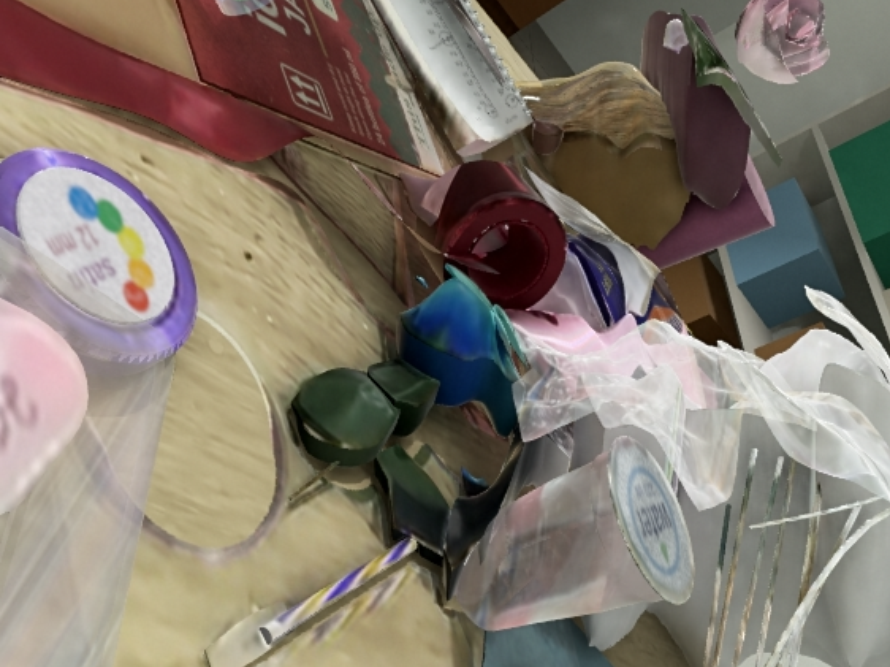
I'd like the distance from the camera to the blue artificial flower. No need to be exact. Write numbers in words.
thirty-seven centimetres
For a two-finger grasp, how wide is the translucent plastic tub? No need to be exact. Write numbers in words.
six centimetres
Guess the length of the translucent plastic tub. No need to be exact. Write numbers in words.
nine centimetres
The translucent plastic tub located at (x=517, y=571) and the dark green leaves located at (x=344, y=409): distance? No need to be exact. Write numbers in words.
nine centimetres
